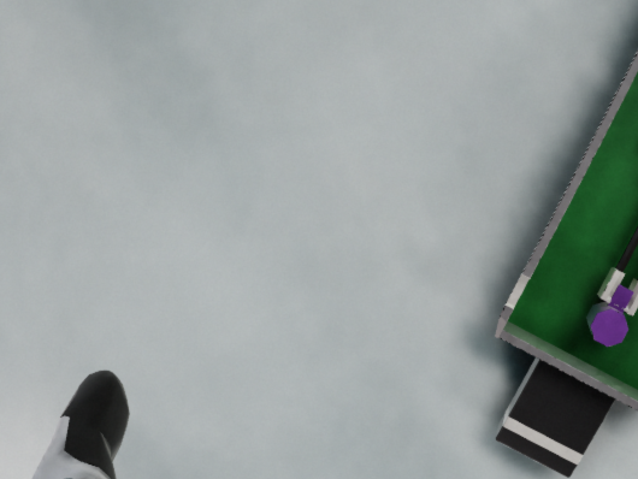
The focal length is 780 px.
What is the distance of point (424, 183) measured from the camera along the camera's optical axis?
28.4cm

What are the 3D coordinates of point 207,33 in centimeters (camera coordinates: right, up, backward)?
(-4.6, 8.3, -30.8)

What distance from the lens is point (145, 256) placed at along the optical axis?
31.7 centimetres

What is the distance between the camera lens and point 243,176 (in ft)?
0.998

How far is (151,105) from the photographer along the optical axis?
12.42 inches

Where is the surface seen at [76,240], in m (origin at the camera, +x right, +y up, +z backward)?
(-0.105, 0.000, -0.327)

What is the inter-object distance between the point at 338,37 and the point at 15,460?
239 millimetres

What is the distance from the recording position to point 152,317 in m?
0.317

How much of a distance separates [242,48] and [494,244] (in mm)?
125

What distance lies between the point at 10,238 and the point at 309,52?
159mm

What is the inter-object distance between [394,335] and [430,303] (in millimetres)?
18

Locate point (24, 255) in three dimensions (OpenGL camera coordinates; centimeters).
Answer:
(-13.3, -0.6, -33.5)

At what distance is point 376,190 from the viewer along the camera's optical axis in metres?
0.289

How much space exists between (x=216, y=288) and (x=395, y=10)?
12.8cm

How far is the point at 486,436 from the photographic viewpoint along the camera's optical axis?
28.0cm

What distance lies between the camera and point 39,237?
0.333 meters

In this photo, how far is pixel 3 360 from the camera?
0.341 m
